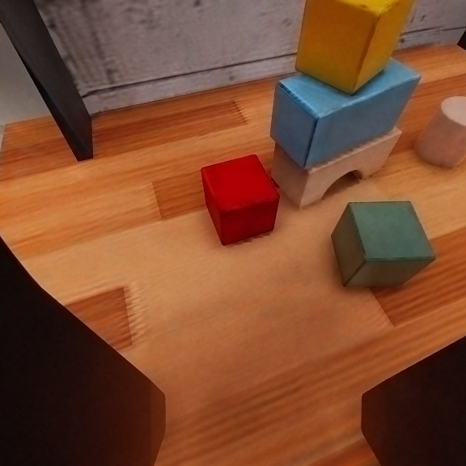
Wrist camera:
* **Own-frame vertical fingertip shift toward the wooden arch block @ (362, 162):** Up
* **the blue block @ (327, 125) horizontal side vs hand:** Right
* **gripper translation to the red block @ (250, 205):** Left: 0.2 cm, then up: 6.4 cm, then forward: 4.1 cm
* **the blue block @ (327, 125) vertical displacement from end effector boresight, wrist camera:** Up: 9.6 cm
